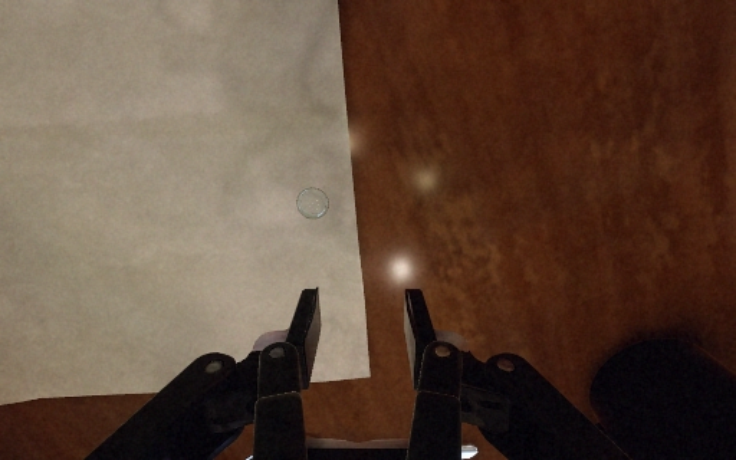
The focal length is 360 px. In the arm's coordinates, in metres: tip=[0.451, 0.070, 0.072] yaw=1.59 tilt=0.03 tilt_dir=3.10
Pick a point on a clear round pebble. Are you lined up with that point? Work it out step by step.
Clear round pebble: pixel (315, 200)
Going straight down, the gripper lands at: (363, 256)
Offset right in the image ≈ -0.025 m
Offset up in the image ≈ 0.036 m
Image right, in the arm's axes = (cos(yaw), sin(yaw)) = (cos(1.59), sin(1.59)) = (-0.019, 1.000)
Image up, in the arm's axes = (-sin(yaw), cos(yaw)) = (-1.000, -0.019)
Move = offset right * image right + offset up * image up = -0.025 * (-0.019, 1.000) + 0.036 * (-1.000, -0.019) = (-0.036, -0.026) m
Goal = tip + move = (0.451, 0.070) + (-0.036, -0.026) = (0.415, 0.044) m
Distance to move = sqrt((-0.036)^2 + (-0.026)^2) = 0.044 m
Lined up (within 0.02 m)? 0.044 >= 0.02, so no
